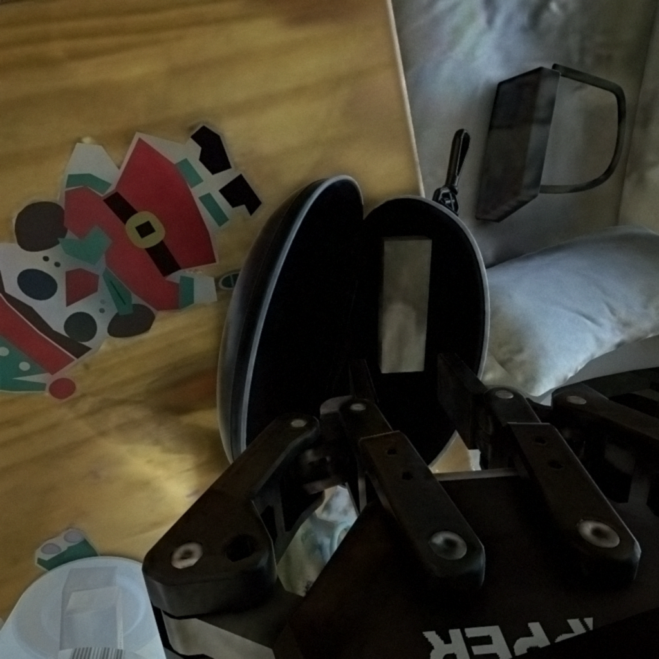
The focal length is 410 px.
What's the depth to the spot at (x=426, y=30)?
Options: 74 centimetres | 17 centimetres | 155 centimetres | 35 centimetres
74 centimetres

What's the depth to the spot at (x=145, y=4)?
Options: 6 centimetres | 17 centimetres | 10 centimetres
17 centimetres

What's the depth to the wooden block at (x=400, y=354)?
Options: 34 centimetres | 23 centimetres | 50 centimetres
23 centimetres

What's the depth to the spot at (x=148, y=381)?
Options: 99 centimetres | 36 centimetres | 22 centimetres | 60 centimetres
22 centimetres

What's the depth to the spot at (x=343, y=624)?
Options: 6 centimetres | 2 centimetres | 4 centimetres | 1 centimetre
6 centimetres

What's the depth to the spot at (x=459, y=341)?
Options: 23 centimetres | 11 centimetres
23 centimetres

